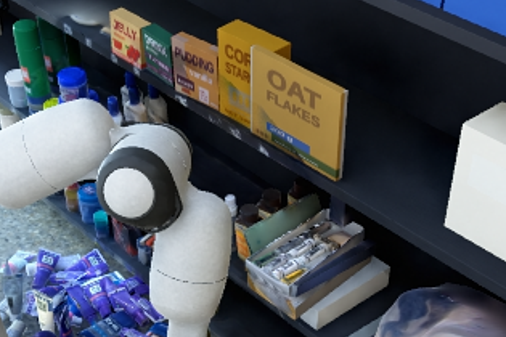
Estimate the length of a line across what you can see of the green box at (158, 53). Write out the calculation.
Actual size ≈ 8.9 cm
Endpoints: (157, 24), (159, 76)
Apparent size = √((159 − 157)² + (76 − 24)²) = 52 px
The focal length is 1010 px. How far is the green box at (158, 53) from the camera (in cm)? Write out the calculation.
Distance = focal length × actual size ÷ apparent size = 1010 × 8.9 ÷ 52 = 172.9 cm
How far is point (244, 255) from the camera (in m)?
1.875
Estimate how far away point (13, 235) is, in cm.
239.8
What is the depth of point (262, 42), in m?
1.550
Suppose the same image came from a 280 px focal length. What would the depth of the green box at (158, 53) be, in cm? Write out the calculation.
Distance = focal length × actual size ÷ apparent size = 280 × 8.9 ÷ 52 = 47.9 cm
